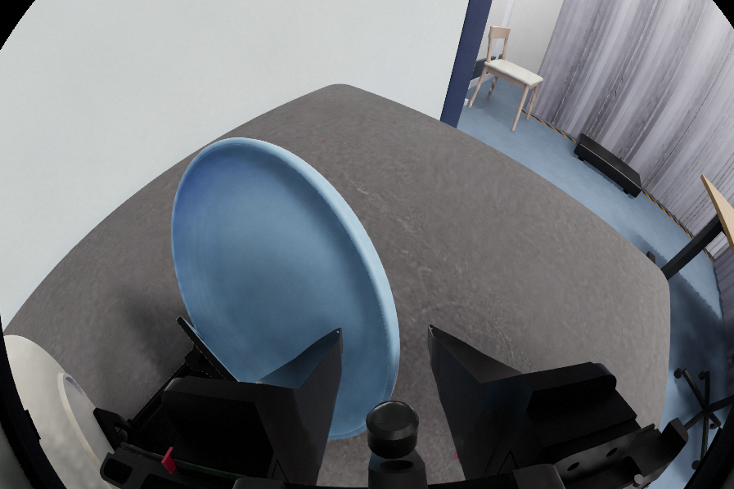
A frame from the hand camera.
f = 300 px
[request] Starting from the current fingertip position, how should the arm move in the gripper frame to reach the spot at pixel (622, 383)?
1: left 0.297 metres, up 0.143 metres, forward 0.080 metres 2: left 0.297 metres, down 0.143 metres, forward 0.080 metres 3: right 0.297 metres, down 0.143 metres, forward 0.080 metres 4: right 0.297 metres, up 0.143 metres, forward 0.080 metres
[reply] 3
[request] Tell me the along-axis distance from the gripper's tips to the spot at pixel (657, 379).
1: 0.078 metres 2: 0.043 metres
[reply] 1
[request] Across and up/down, how far is the spot at pixel (506, 336) from where the TCP is pointing?
1: right 0.131 metres, down 0.087 metres 2: right 0.131 metres, up 0.087 metres 3: left 0.131 metres, up 0.087 metres 4: left 0.131 metres, down 0.087 metres
[reply] 1
[request] Advance the TCP 0.088 metres along its approach direction: would it remain short of the spot at pixel (506, 336)?
1: No 2: Yes
[reply] 2
[request] How far is the spot at pixel (657, 379) from the tool's pointing line, up or down, in the wrist camera image?
1: down 0.155 metres 2: up 0.155 metres
[reply] 1
